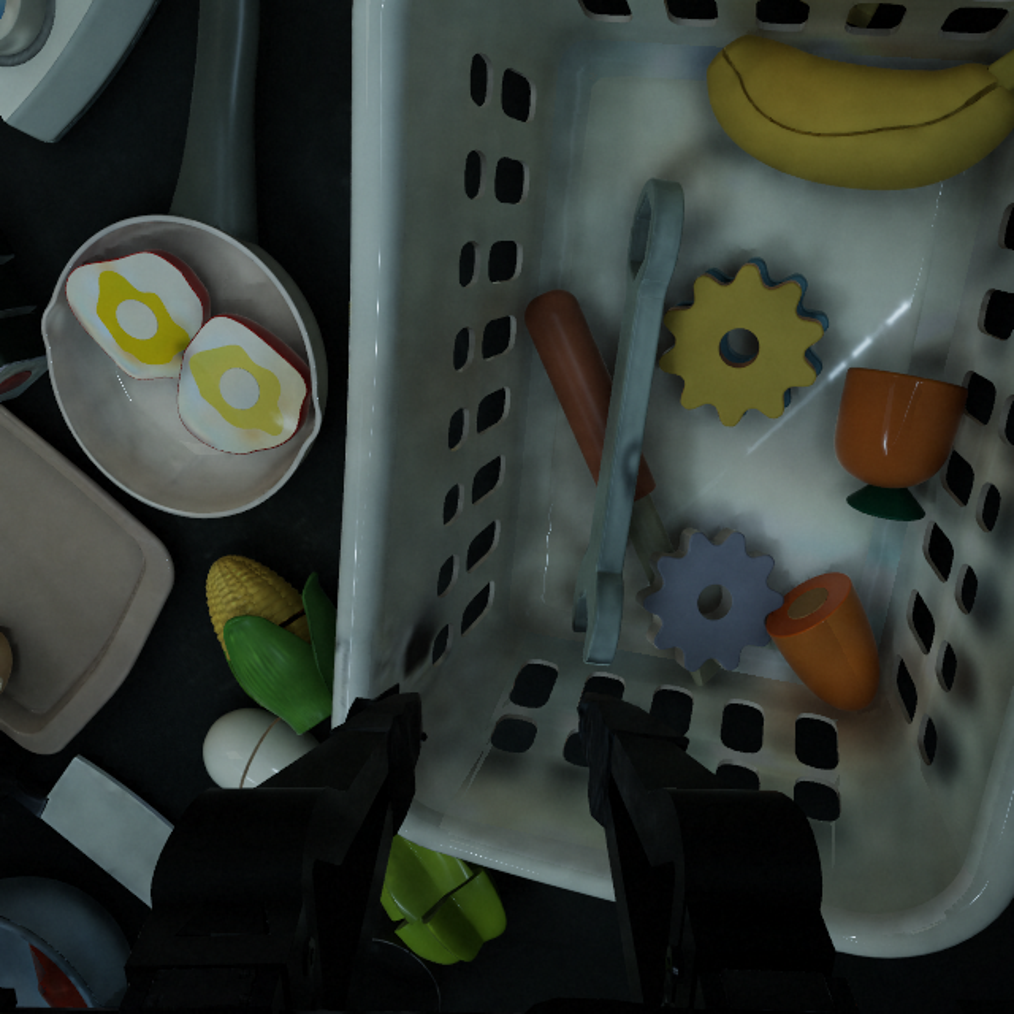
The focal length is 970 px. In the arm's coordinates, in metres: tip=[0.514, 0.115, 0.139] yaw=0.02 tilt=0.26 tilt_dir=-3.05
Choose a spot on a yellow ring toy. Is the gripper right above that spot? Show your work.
Yellow ring toy: at (758, 298)
Going straight down, the gripper lands at: (598, 522)
Offset right in the image: about 0.047 m
Offset up in the image: about 0.075 m
Image right, in the arm's axes = (cos(yaw), sin(yaw)) = (cos(0.02), sin(0.02)) = (1.000, 0.020)
Image up, in the arm's axes = (-sin(yaw), cos(yaw)) = (-0.020, 1.000)
Move = offset right * image right + offset up * image up = 0.047 * (1.000, 0.020) + 0.075 * (-0.020, 1.000) = (0.045, 0.076) m
Goal = tip + move = (0.514, 0.115) + (0.045, 0.076) = (0.559, 0.191) m
Length of the move = sqrt(0.045^2 + 0.076^2) = 0.088 m
Lined up (within 0.02 m)? 0.088 >= 0.02, so no
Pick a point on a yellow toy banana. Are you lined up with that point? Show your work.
Yellow toy banana: at (953, 124)
Going straight down, the gripper lands at: (598, 522)
Offset right in the image: about 0.096 m
Offset up in the image: about 0.126 m
Image right, in the arm's axes = (cos(yaw), sin(yaw)) = (cos(0.02), sin(0.02)) = (1.000, 0.020)
Image up, in the arm's axes = (-sin(yaw), cos(yaw)) = (-0.020, 1.000)
Move = offset right * image right + offset up * image up = 0.096 * (1.000, 0.020) + 0.126 * (-0.020, 1.000) = (0.093, 0.128) m
Goal = tip + move = (0.514, 0.115) + (0.093, 0.128) = (0.607, 0.243) m
Length of the move = sqrt(0.093^2 + 0.128^2) = 0.158 m
Lined up (within 0.02 m)? 0.158 >= 0.02, so no
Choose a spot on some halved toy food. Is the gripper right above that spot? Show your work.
Halved toy food: at (259, 400)
Going straight down, the gripper lands at: (598, 522)
Offset right in the image: about -0.134 m
Offset up in the image: about 0.032 m
Image right, in the arm's axes = (cos(yaw), sin(yaw)) = (cos(0.02), sin(0.02)) = (1.000, 0.020)
Image up, in the arm's axes = (-sin(yaw), cos(yaw)) = (-0.020, 1.000)
Move = offset right * image right + offset up * image up = -0.134 * (1.000, 0.020) + 0.032 * (-0.020, 1.000) = (-0.135, 0.029) m
Goal = tip + move = (0.514, 0.115) + (-0.135, 0.029) = (0.379, 0.144) m
Length of the move = sqrt((-0.135)^2 + 0.029^2) = 0.138 m
Lined up (within 0.02 m)? 0.138 >= 0.02, so no
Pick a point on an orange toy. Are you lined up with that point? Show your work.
Orange toy: at (916, 415)
Going straight down, the gripper lands at: (598, 522)
Offset right in the image: about 0.096 m
Offset up in the image: about 0.043 m
Image right, in the arm's axes = (cos(yaw), sin(yaw)) = (cos(0.02), sin(0.02)) = (1.000, 0.020)
Image up, in the arm's axes = (-sin(yaw), cos(yaw)) = (-0.020, 1.000)
Move = offset right * image right + offset up * image up = 0.096 * (1.000, 0.020) + 0.043 * (-0.020, 1.000) = (0.095, 0.045) m
Goal = tip + move = (0.514, 0.115) + (0.095, 0.045) = (0.609, 0.160) m
Length of the move = sqrt(0.095^2 + 0.045^2) = 0.105 m
Lined up (within 0.02 m)? 0.105 >= 0.02, so no
